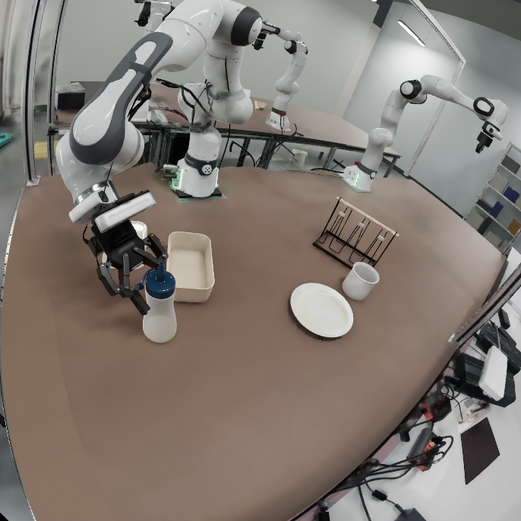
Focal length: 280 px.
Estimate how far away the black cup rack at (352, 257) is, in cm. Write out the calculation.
Actual size ≈ 18.7 cm
Edge pixels: (339, 261), (368, 215)
Size in pixels = √((368 − 339)² + (261 − 215)²) = 54 px
Depth = focal length × actual size ÷ size in pixels = 280 × 18.7 ÷ 54 = 97.0 cm
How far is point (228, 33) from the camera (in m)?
0.517
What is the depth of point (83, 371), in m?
0.380
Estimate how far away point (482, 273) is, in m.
1.358
